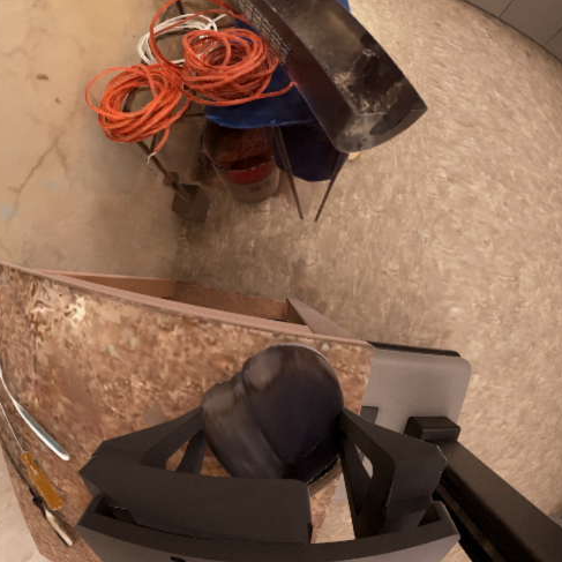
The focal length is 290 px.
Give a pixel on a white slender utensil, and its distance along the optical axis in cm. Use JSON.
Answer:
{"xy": [51, 442], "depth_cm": 17.0}

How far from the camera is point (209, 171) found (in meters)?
0.849

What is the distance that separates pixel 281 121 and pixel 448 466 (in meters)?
0.681

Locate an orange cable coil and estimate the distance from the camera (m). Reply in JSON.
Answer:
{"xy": [235, 87], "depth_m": 0.293}

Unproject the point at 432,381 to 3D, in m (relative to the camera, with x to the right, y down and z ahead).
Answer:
(0.387, 0.259, 0.641)

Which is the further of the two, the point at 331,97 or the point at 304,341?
the point at 331,97

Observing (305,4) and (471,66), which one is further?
(471,66)

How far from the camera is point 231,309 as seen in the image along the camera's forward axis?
2.112 ft

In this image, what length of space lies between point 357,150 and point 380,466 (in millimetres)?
322

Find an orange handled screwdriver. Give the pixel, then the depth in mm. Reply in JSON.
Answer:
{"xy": [37, 481], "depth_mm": 159}

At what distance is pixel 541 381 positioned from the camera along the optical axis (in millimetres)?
854

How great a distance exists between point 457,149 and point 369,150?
0.372 meters

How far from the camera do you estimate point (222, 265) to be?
0.845 metres

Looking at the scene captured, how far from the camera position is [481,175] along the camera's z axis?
0.862m

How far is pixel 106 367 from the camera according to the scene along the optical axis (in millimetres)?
179

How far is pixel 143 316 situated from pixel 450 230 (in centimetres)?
97.2

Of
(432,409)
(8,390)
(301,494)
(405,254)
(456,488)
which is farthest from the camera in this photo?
(405,254)

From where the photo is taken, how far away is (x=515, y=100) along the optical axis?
87.4 cm

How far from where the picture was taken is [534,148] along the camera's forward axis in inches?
34.28

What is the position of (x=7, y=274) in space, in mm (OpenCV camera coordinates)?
(-248, -5, 178)
